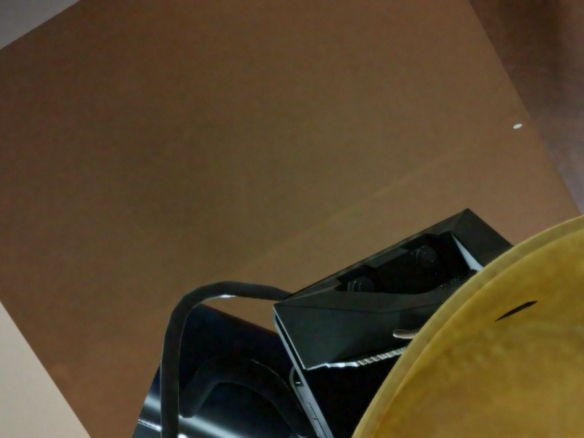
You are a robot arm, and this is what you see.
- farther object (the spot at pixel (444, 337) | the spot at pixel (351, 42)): The spot at pixel (351, 42).
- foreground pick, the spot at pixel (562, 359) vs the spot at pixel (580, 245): The spot at pixel (580, 245).
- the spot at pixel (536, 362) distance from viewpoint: 13.6 centimeters.
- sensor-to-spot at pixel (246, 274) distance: 91.0 centimeters.
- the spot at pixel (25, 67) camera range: 87.5 centimeters.
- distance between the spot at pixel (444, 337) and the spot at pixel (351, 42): 78.0 centimeters.
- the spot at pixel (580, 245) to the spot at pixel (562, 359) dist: 4.5 centimeters.
